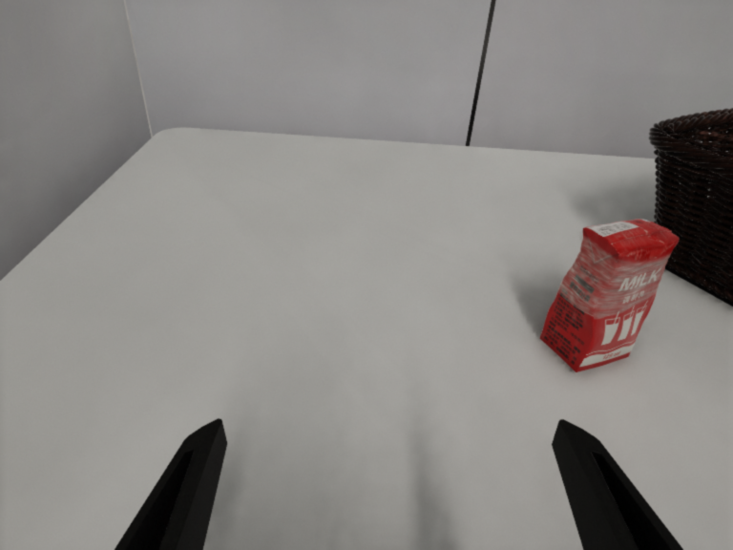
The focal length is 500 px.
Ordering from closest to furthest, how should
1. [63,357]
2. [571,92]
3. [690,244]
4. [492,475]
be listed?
[492,475] → [63,357] → [690,244] → [571,92]

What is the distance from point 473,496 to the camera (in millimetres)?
238

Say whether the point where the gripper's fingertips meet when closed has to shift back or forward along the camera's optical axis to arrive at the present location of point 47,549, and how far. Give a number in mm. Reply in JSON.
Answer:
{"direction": "forward", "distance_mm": 82}

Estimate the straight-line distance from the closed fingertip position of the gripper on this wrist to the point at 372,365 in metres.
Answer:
0.18

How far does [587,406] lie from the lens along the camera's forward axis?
0.941 feet

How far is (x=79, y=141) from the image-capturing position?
46.7cm

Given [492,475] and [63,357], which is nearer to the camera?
[492,475]

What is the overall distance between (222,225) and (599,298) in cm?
29.8

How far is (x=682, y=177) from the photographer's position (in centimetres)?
36.2

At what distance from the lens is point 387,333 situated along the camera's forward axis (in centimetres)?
32.7

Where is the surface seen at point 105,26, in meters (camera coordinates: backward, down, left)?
(-0.509, -0.253, 0.266)

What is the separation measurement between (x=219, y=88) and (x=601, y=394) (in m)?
0.53

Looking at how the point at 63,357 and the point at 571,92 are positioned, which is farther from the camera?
the point at 571,92

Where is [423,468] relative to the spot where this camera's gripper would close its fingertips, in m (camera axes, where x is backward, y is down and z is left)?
(-0.122, 0.054, -0.022)

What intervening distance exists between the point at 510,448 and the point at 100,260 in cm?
31.5

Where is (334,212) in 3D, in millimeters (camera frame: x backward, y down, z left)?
(-456, -57, 29)

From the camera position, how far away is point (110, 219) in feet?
1.39

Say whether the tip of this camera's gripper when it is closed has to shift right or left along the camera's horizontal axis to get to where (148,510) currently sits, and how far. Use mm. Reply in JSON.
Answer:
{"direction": "left", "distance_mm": 50}

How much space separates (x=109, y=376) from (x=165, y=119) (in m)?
0.44

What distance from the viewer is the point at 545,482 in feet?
0.81

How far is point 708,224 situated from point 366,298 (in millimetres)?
254

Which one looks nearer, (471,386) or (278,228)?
(471,386)

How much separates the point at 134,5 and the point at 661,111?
2.012ft

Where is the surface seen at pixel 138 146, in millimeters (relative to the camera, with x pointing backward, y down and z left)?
(-600, -154, 274)

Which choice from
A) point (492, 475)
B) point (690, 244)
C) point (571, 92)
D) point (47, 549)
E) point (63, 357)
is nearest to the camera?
point (47, 549)

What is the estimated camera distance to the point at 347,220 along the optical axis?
44.6 cm

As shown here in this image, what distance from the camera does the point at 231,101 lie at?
0.60 metres
